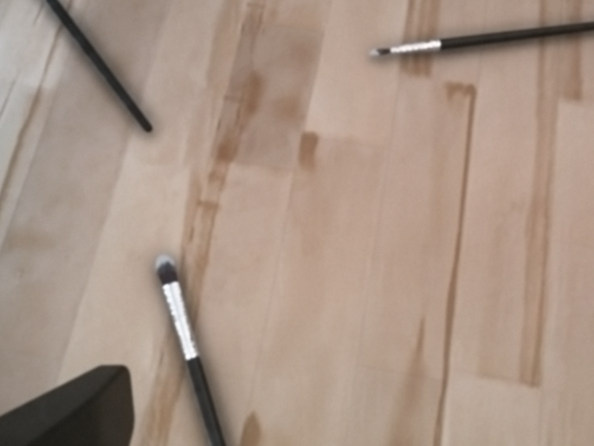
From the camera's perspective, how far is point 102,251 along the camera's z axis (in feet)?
1.22

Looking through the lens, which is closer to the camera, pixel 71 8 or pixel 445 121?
pixel 445 121

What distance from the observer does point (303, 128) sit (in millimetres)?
395

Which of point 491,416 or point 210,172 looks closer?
point 491,416

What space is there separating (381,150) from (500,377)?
0.421ft

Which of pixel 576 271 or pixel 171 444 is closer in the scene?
pixel 171 444

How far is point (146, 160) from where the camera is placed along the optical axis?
1.278 ft

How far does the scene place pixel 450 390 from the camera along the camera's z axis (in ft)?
1.14

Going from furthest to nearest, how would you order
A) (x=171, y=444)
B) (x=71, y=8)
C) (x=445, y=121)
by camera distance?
(x=71, y=8), (x=445, y=121), (x=171, y=444)

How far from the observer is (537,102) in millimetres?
400

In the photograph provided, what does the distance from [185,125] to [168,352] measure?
120mm

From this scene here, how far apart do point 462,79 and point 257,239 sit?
5.69 inches

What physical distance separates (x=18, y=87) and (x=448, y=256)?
245 millimetres

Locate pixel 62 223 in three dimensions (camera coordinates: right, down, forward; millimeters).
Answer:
(-117, 0, 378)

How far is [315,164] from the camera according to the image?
1.272ft

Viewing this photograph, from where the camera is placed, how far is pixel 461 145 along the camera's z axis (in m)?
0.39

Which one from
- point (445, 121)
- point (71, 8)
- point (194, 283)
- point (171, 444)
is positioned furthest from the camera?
point (71, 8)

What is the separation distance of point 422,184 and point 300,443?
0.14 meters

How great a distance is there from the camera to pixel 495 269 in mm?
367

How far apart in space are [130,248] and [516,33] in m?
0.24

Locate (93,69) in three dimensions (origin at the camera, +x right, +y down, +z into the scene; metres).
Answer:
(-0.111, -0.084, 0.409)

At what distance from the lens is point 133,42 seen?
415 millimetres

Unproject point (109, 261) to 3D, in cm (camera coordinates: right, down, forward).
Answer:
(-9.2, 1.9, 37.0)
